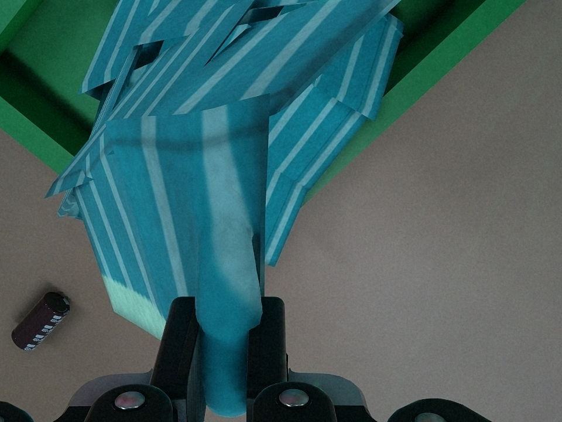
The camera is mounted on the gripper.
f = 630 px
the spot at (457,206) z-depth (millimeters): 616
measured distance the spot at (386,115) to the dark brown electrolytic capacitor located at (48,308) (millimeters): 375
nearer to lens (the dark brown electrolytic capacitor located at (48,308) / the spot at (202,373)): spot at (202,373)
